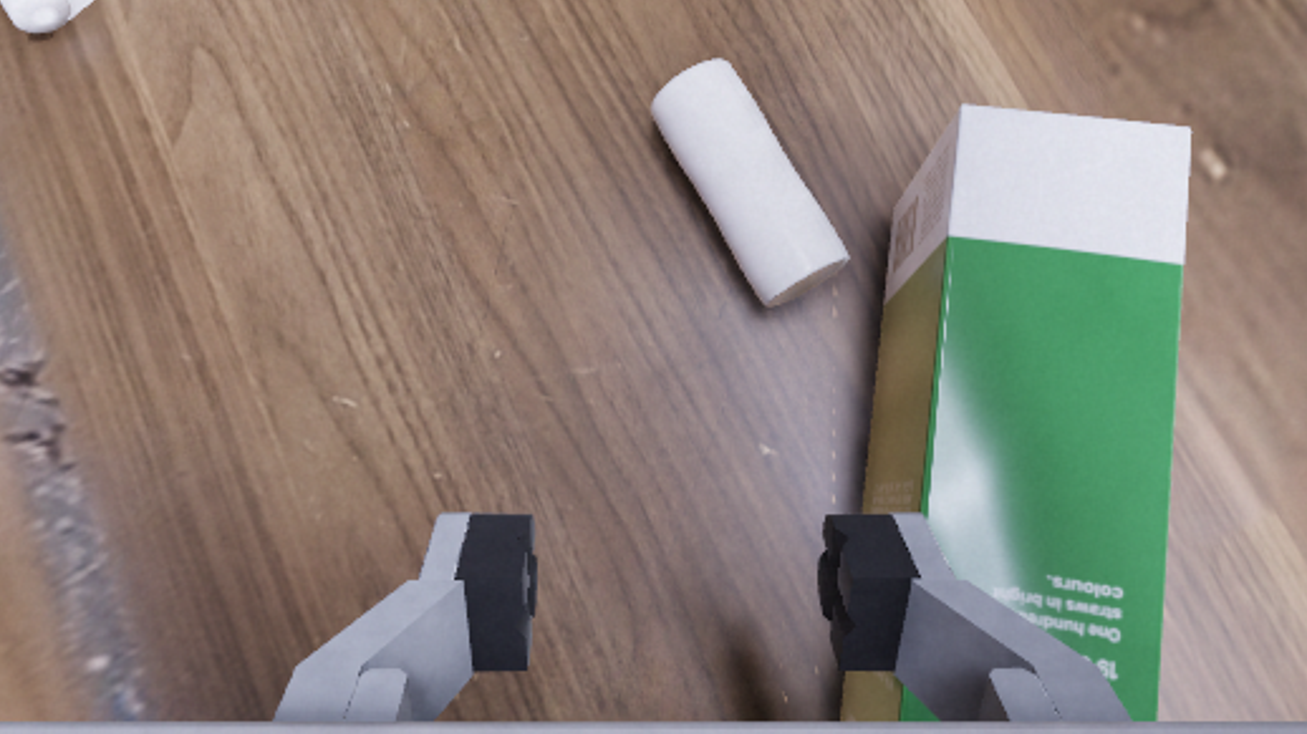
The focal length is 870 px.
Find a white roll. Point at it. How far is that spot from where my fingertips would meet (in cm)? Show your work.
Where the fingertips would meet: pixel (678, 544), depth: about 14.1 cm
White roll: pixel (717, 109), depth: about 27.8 cm
Forward = object depth - fingertip depth = 27.8 - 14.1 = 13.7 cm
Right of the fingertips: about 2.1 cm
Down from the fingertips: about -10.7 cm
Distance = sqrt(forward^2 + right^2 + down^2) = sqrt(13.7^2 + 2.1^2 + (-10.7)^2) = 17.5 cm
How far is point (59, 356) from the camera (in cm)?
31.2
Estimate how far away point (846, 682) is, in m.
0.265
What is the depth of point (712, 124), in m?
0.278
